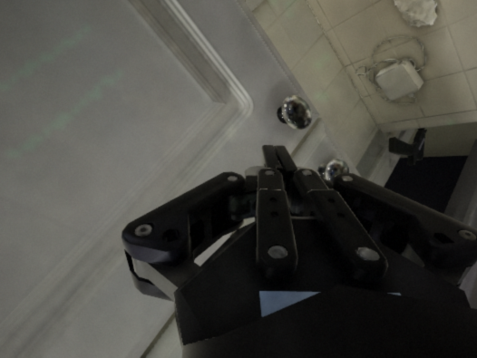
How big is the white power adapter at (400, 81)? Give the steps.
Real span: about 10.0 cm
Edges: (389, 65), (410, 96)
Apparent span = sqrt((410 - 389)^2 + (96 - 65)^2) = 37 px
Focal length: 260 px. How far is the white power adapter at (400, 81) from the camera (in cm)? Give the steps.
Distance from the camera = focal length * real span / apparent span = 260 * 10.0 / 37 = 70.3 cm
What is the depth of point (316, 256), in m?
0.082
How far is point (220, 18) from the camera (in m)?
0.205
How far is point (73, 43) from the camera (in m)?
0.156
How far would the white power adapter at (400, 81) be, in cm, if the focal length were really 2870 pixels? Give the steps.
Distance from the camera = focal length * real span / apparent span = 2870 * 10.0 / 37 = 775.7 cm
